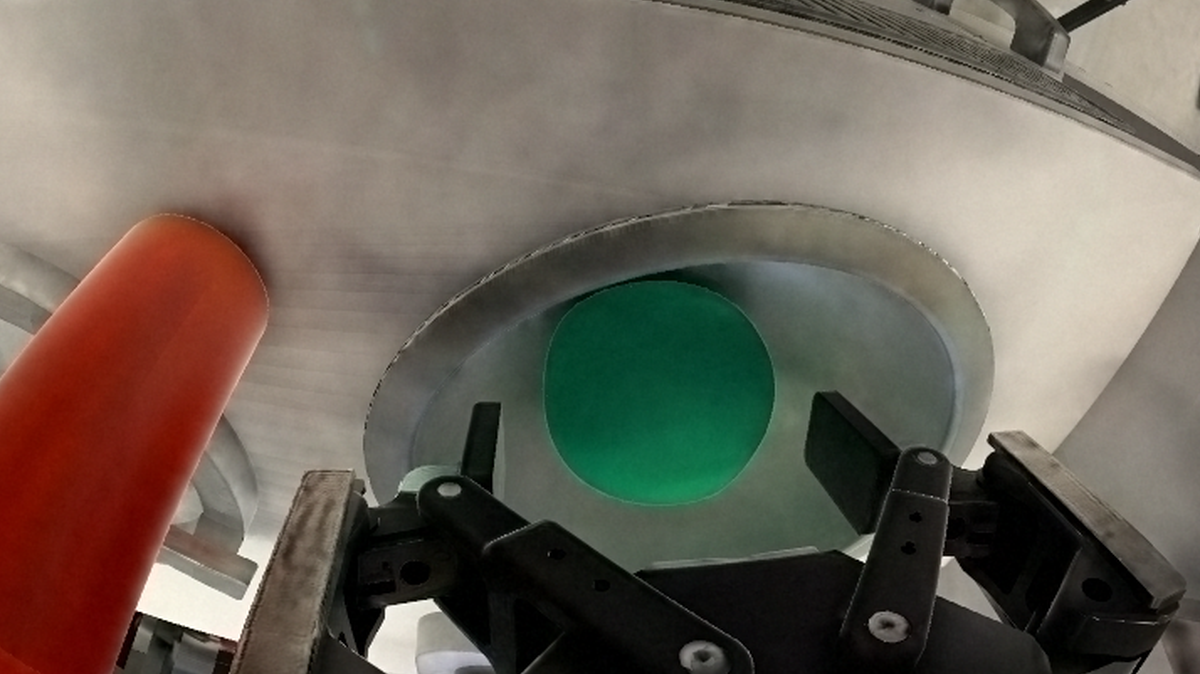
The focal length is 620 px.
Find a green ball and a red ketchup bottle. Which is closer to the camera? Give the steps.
Green ball: at (647, 415), depth ≈ 14.3 cm
Red ketchup bottle: at (26, 479), depth ≈ 5.3 cm
Compare the depths: 5.3 < 14.3
Answer: red ketchup bottle
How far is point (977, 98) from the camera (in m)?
0.085
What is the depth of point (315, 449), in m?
0.144
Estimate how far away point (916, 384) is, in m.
0.147
